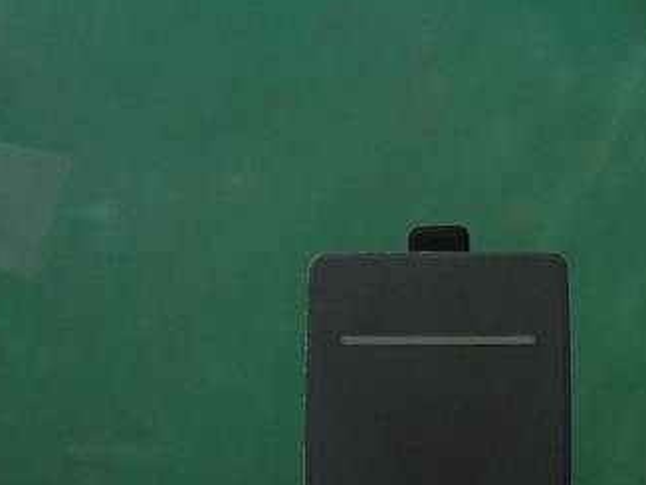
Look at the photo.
What's the depth to pixel x=222, y=82? Reply in plain English.
Answer: 20.2 centimeters, roughly.
i need the depth for pixel x=639, y=474
Reply in plain English.
Answer: 14.5 centimeters.
From where the camera sits, does pixel x=472, y=272 lie nearer than pixel x=157, y=291? Reply YES or NO.
Answer: YES
Depth reading at pixel x=230, y=365? Reply in plain English.
Answer: That's 17.6 centimeters.
Tell me the distance between pixel x=224, y=84 and pixel x=224, y=64. Reply in plain English.
Answer: Just about 0.8 centimeters.
Tell me the distance from the camera to pixel x=224, y=64. Reply in plain English.
Answer: That's 20.4 centimeters.
what depth is pixel x=224, y=84 at
Reply in plain English.
Answer: 20.1 centimeters from the camera.
how far between pixel x=472, y=272 and pixel x=230, y=365
Reply in plain English.
Answer: Somewhere around 10.3 centimeters.
